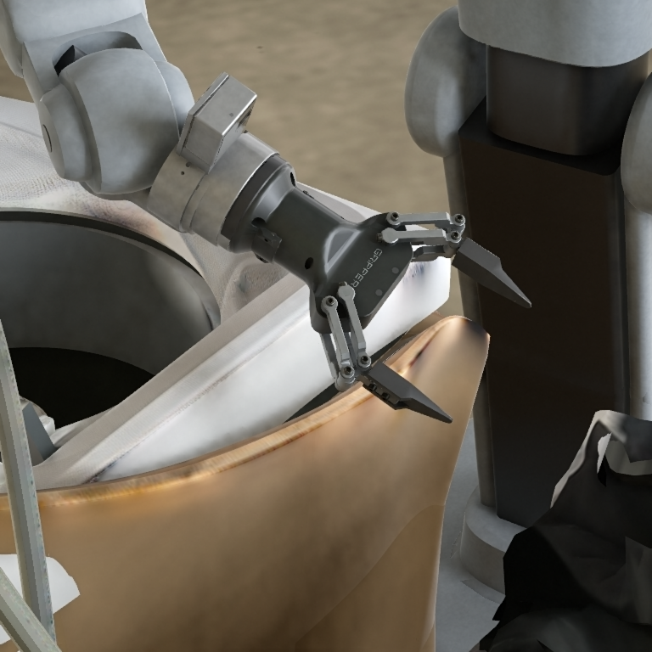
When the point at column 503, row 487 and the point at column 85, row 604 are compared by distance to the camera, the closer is the point at column 85, row 604.
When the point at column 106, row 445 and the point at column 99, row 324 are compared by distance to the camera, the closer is the point at column 106, row 445.
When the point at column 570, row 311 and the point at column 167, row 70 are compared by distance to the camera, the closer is the point at column 167, row 70.
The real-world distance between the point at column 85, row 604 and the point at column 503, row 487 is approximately 87 cm.
